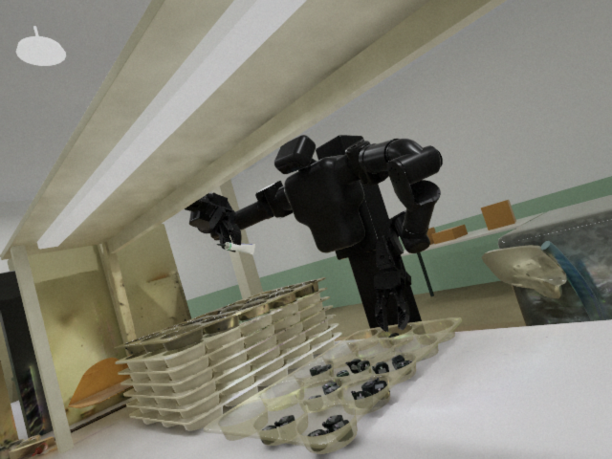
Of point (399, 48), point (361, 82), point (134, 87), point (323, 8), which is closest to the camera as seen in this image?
point (323, 8)

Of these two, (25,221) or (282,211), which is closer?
(25,221)

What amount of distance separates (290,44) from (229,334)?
0.737 metres

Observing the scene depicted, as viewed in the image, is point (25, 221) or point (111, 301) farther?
point (111, 301)

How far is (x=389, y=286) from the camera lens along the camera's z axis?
3.616 feet

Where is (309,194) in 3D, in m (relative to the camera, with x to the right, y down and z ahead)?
(0.012, -0.126, 1.369)

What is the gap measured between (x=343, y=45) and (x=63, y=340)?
1351 mm

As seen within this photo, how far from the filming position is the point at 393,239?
1.152 m

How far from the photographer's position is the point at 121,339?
1.435 meters

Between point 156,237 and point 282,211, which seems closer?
point 282,211

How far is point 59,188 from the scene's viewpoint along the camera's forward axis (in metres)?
0.737

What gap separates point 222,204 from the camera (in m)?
1.343

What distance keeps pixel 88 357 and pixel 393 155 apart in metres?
1.245

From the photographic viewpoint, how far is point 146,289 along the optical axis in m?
1.549

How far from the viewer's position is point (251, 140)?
29.61 inches

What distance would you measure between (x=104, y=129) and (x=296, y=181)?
87.5 centimetres

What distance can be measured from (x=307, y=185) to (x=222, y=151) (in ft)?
1.941

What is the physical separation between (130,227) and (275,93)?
81.1 centimetres

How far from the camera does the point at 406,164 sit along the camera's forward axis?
94.0 cm

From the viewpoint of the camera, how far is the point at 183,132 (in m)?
0.651

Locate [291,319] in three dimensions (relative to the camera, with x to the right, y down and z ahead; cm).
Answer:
(-4.5, 27.5, 115.6)

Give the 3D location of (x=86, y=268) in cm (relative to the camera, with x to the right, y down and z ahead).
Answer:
(-82.4, 14.5, 142.5)

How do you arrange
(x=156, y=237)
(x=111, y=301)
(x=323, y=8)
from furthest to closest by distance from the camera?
(x=156, y=237)
(x=111, y=301)
(x=323, y=8)
